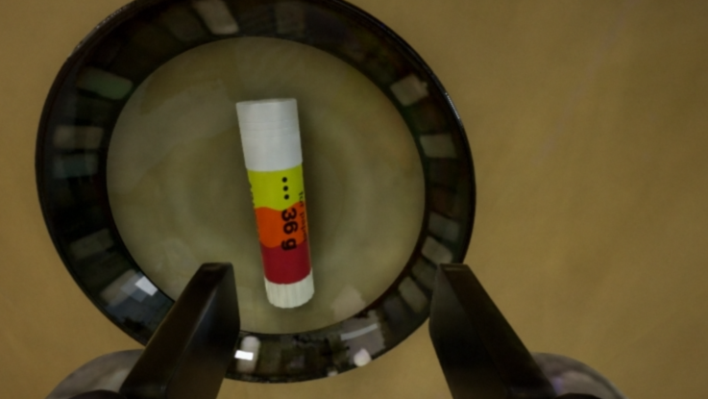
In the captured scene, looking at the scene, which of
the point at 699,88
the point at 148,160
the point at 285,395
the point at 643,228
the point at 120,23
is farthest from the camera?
the point at 285,395

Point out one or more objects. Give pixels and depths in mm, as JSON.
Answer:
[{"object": "glue stick", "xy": [286, 223], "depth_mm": 172}]

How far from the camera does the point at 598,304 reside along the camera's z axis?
10.32 inches

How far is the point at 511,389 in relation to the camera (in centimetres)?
4.9

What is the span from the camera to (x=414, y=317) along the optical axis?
0.591 ft

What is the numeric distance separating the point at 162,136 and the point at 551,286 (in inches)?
10.81

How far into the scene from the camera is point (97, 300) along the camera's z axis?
161 mm

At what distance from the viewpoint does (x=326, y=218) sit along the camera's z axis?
0.212 m

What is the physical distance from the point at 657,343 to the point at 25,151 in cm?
46.9

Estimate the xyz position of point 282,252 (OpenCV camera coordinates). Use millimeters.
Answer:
(-39, 29, 177)

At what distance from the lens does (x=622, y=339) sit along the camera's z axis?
27.7 centimetres

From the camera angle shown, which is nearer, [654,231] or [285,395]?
[654,231]

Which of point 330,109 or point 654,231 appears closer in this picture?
point 330,109

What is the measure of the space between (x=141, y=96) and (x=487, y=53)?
179mm

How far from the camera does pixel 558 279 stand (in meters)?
0.251

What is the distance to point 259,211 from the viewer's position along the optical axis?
0.560ft

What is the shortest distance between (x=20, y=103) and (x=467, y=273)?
0.247 m

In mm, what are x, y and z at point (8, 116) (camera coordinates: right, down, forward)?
(-199, -47, 180)
